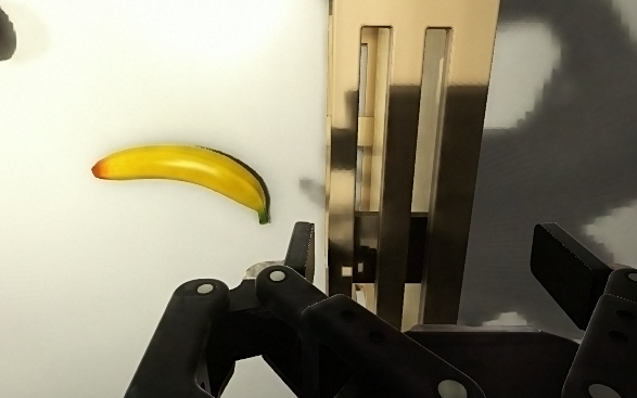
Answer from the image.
Prompt: Depth to the spot at (595, 313), please. I need it in mm. Just the number.
Response: 88

Prompt: Which object lies further away from the lens, the spot at (627, 21) or the spot at (35, 354)?
Response: spot at (35, 354)

Prompt: Please tell me the depth of the spot at (576, 184) as seen from the camera. I need it in mm. Just the number.
Response: 433

Prompt: depth from camera for the yellow banana located at (131, 159)
I need it in mm. Just the number.
Response: 399

Prompt: Based on this photo, what's the distance between the spot at (189, 66) and the yellow banana located at (131, 159)? I need it in mm. Just the number.
Response: 108

Prompt: camera to the spot at (242, 84) distance pls
I need it in mm. Just the number.
Response: 403

Prompt: Camera-to-spot at (611, 86) range? I need it in mm. Just the number.
Response: 395

